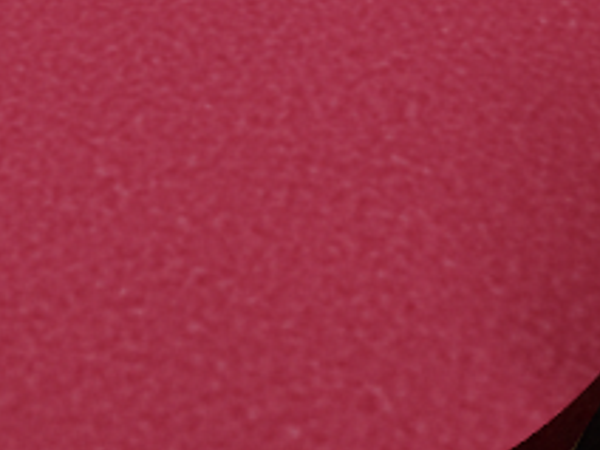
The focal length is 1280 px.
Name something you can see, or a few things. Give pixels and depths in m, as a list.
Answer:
- pink round cleaning sponge (55,287): 0.113 m

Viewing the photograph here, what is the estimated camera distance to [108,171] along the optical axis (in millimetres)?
122

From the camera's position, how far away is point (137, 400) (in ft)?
0.351

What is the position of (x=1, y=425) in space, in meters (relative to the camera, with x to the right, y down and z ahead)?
(-0.025, 0.017, 0.105)

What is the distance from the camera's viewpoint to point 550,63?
5.19 inches

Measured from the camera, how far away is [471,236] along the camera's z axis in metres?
0.119

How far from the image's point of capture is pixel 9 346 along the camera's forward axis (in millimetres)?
110

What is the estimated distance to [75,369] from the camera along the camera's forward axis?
0.108 metres

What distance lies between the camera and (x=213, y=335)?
0.111 meters

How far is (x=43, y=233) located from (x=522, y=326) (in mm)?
44

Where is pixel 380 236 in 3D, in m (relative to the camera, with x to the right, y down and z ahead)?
(0.007, 0.001, 0.118)

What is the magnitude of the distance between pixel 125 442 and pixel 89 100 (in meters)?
0.038

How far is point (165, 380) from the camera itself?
0.355ft
